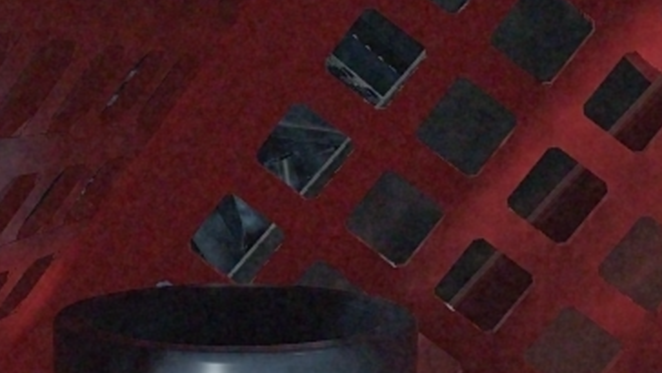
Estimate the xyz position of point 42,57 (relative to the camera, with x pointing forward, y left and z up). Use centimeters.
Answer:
(9.8, 2.2, 1.0)

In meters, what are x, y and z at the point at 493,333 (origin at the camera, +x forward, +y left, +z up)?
(0.138, -0.017, -0.015)

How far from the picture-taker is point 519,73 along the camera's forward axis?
13.3cm

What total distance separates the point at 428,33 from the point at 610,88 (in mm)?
425

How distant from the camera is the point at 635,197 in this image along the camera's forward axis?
13.5 cm

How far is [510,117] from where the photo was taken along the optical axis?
1.793 ft

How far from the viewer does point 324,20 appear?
133 mm

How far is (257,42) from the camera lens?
13.2 cm

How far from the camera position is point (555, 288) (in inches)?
5.38

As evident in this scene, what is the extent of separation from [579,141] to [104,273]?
0.051 meters

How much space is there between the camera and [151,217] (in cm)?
13.6

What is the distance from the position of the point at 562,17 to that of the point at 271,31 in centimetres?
42.3

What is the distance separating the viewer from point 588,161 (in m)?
0.135

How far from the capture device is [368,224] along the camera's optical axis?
21.81 inches

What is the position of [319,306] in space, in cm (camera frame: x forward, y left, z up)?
(13.1, 0.1, -1.2)

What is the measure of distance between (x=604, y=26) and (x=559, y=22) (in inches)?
16.38
